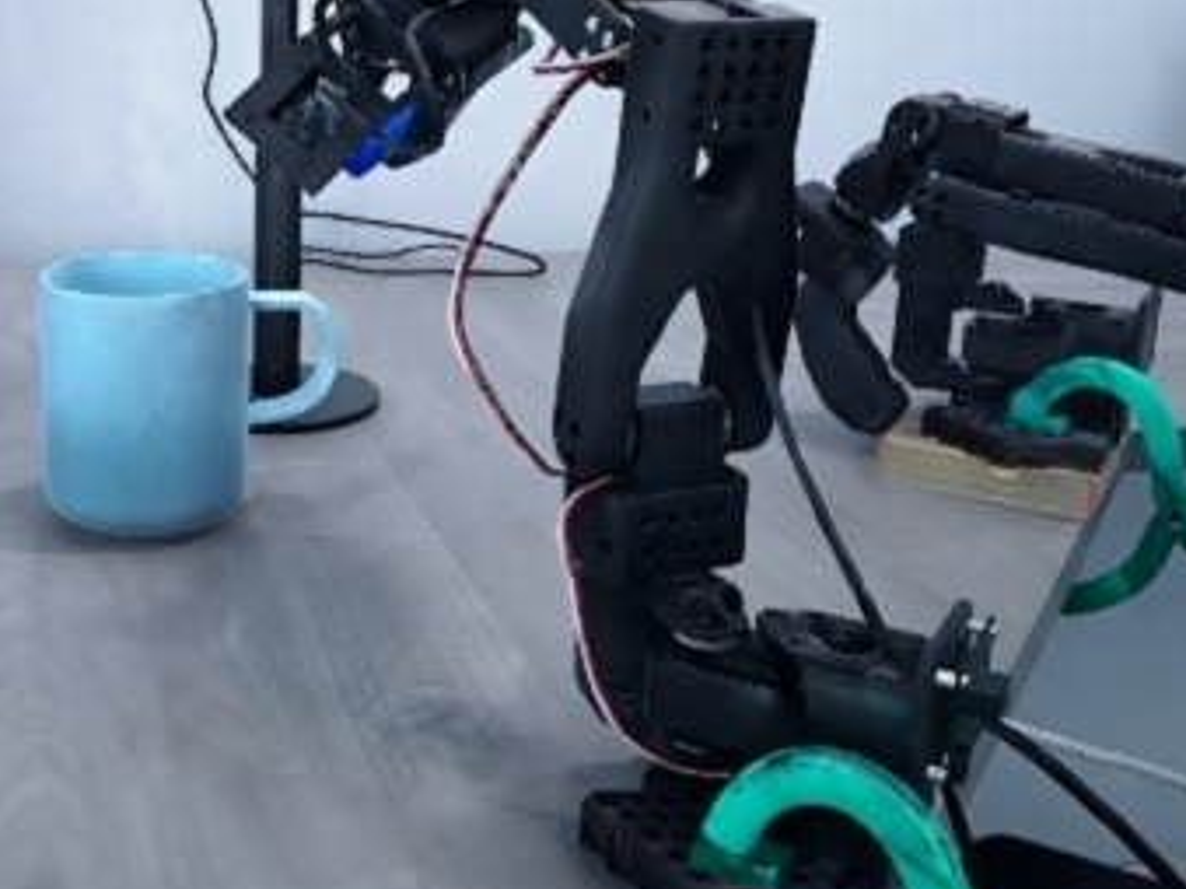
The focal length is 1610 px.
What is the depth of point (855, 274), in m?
0.845
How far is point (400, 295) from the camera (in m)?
1.176
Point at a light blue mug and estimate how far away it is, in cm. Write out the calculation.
Position in the image: (152, 330)
Edge pixels: (42, 393), (324, 393)
Apparent size = 324 − 42 = 282 px
Real size ≈ 12.8 cm
Distance from the camera = focal length × real size / apparent size = 1610 × 12.8 / 282 = 73.1 cm
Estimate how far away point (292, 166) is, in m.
0.598
